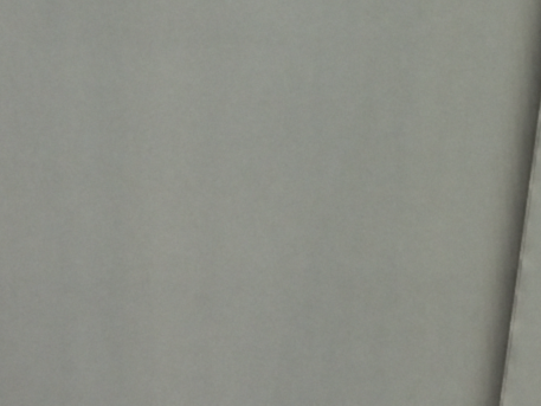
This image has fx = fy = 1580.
What depth would a depth sensor at the camera report for the spot at pixel (77, 153)?
Answer: 40.1 cm.
From the camera, how far is the spot at pixel (272, 341)?
Answer: 42.3 cm.
Find the distance between the spot at pixel (137, 219) and the spot at pixel (77, 153).
Answer: 2.4 cm.
